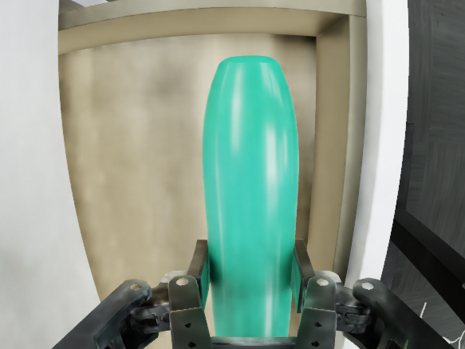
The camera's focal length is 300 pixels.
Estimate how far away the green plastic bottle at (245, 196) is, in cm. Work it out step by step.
Real size ~ 4.4 cm
Endpoints: (203, 196), (297, 196)
Size in pixels = 297 - 203 = 94 px
Distance from the camera = focal length * real size / size in pixels = 300 * 4.4 / 94 = 14.0 cm
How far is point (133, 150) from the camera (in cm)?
25.9
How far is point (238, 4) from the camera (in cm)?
15.0
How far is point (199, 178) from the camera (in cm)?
27.0
